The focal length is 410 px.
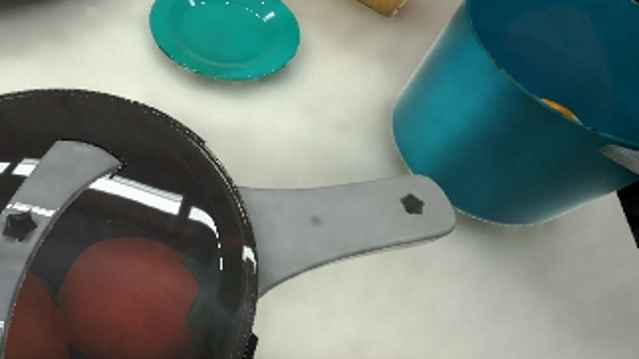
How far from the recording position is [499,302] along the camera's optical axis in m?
0.23

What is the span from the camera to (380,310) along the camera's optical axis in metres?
0.21

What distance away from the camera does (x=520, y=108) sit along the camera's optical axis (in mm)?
193

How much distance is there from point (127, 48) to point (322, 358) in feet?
0.69

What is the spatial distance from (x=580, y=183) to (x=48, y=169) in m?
0.21

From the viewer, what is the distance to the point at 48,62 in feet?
0.68

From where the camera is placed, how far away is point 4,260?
0.07 m

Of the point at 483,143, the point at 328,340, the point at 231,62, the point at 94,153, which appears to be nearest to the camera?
the point at 94,153

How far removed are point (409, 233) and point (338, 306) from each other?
0.07 metres

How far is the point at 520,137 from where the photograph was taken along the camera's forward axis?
0.657 feet

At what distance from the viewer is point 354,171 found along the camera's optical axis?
24.5 cm

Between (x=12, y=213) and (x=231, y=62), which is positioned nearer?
(x=12, y=213)

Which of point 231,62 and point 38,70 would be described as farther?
point 231,62

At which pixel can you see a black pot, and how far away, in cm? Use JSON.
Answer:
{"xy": [304, 227], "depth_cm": 12.8}

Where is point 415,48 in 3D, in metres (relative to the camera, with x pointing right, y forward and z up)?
(0.059, 0.326, 0.095)

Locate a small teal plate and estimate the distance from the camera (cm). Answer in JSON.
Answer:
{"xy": [229, 32], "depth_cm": 26.8}

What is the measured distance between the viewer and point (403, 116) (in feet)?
0.82

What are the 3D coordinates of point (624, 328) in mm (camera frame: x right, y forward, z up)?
(138, 251, -73)

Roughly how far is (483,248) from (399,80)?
12.1cm

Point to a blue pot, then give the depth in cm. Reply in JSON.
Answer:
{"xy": [479, 98], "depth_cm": 20.3}
